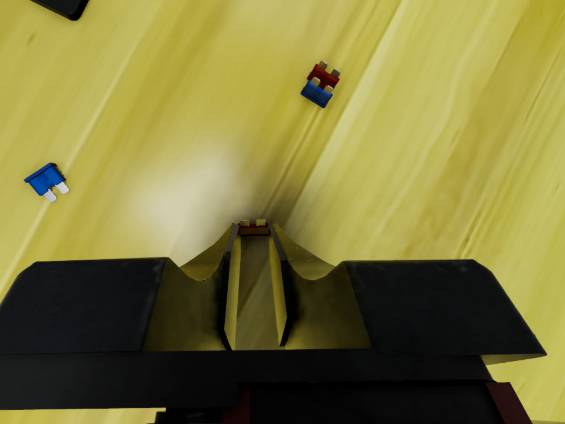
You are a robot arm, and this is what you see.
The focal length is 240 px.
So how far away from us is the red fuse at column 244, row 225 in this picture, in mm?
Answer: 140 mm
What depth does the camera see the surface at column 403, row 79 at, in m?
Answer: 0.183 m
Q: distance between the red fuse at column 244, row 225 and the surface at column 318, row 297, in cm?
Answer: 9.5 cm
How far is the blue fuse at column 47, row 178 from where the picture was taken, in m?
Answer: 0.133 m
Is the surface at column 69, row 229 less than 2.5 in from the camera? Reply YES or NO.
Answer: NO
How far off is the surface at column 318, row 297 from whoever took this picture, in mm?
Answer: 51 mm
